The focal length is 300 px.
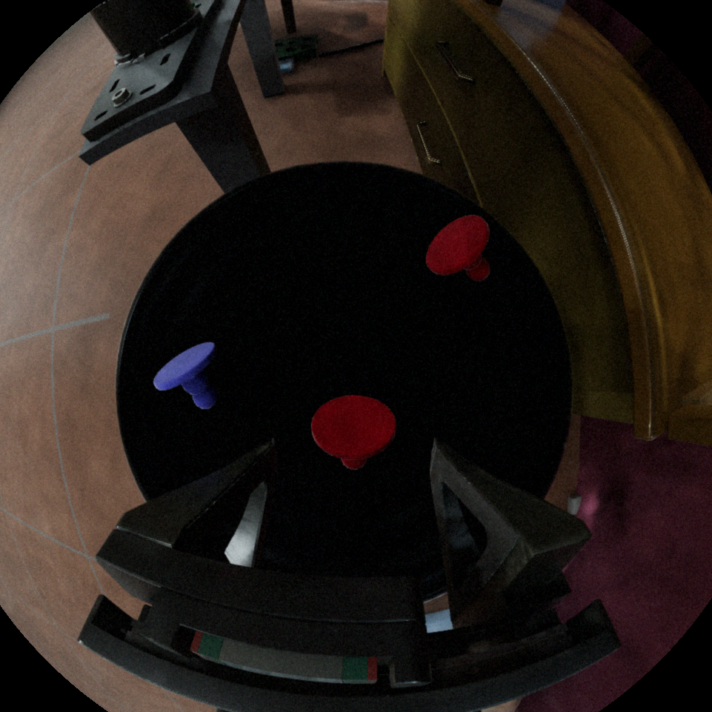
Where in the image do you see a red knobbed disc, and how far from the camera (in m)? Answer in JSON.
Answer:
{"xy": [359, 421], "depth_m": 0.139}

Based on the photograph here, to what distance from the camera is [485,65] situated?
174 millimetres

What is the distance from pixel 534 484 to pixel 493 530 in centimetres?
13.6

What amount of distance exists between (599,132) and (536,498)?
0.715 ft

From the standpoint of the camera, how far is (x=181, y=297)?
16.8 cm

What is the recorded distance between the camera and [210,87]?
95 mm

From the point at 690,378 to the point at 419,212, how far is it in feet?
0.693

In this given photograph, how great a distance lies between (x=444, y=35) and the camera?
205 mm

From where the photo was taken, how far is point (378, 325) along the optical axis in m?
0.176

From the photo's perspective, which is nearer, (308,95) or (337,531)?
(337,531)

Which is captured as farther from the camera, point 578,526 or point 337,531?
point 337,531

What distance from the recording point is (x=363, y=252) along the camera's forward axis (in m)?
0.174

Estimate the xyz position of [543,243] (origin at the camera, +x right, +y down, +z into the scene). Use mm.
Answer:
(156, -93, 203)

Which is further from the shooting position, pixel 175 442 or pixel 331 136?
pixel 331 136

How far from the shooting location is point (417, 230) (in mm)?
172

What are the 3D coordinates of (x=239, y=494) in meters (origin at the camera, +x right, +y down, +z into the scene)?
(-0.036, 0.043, 0.080)

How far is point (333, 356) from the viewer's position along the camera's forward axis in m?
0.177

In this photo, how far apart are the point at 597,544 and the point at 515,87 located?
2.314 feet
